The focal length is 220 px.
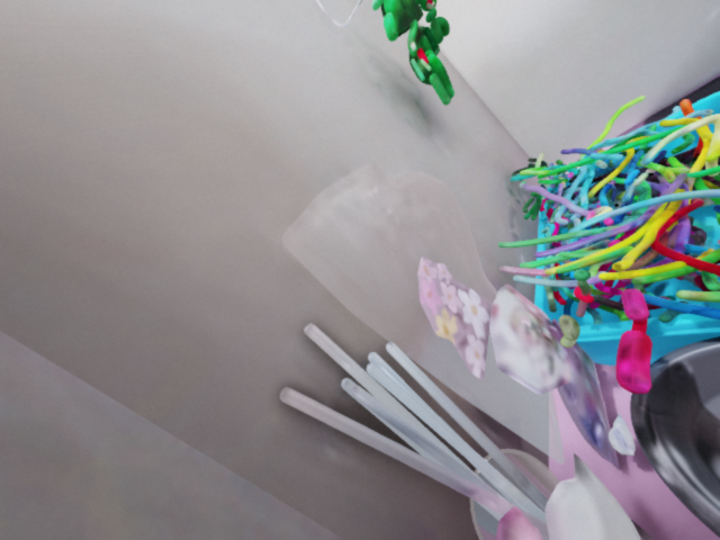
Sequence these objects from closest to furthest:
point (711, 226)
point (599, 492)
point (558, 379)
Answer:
point (599, 492) → point (558, 379) → point (711, 226)

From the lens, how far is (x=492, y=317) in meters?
0.199

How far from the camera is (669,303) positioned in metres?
0.168

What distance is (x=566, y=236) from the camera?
238 mm

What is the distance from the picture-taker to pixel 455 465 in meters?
0.138

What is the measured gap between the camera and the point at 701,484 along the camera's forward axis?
0.138 meters

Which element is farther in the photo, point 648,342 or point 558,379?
point 558,379

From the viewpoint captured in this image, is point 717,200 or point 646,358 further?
point 717,200

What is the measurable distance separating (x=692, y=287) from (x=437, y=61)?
0.375 metres

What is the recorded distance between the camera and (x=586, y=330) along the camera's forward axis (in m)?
0.213

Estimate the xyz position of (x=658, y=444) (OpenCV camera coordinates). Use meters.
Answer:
(0.205, 0.120, 0.153)

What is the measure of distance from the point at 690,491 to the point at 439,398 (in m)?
0.150

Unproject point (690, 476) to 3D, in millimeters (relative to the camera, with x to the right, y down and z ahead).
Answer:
(208, 130, 141)

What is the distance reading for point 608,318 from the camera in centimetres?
26.4

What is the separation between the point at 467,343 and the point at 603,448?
11.6cm

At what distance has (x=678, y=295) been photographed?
0.147 m

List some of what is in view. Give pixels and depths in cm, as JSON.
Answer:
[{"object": "clear plastic bag", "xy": [420, 275], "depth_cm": 19.9}, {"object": "green hanging ornament", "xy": [422, 56], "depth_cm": 28.4}, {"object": "translucent plastic stick", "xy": [307, 402], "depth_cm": 12.7}]

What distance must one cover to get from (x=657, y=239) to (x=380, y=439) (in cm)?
29.9
